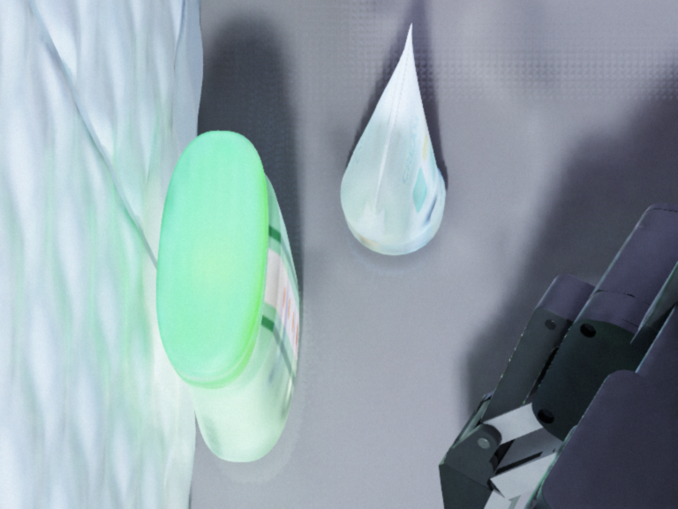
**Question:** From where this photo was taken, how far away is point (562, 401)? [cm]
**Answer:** approximately 64.2 cm

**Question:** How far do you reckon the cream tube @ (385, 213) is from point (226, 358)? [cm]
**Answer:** approximately 9.6 cm

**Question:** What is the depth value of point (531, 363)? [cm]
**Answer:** approximately 66.5 cm

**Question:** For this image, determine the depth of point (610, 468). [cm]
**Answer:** approximately 53.3 cm

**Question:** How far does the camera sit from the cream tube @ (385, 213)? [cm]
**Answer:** approximately 75.6 cm

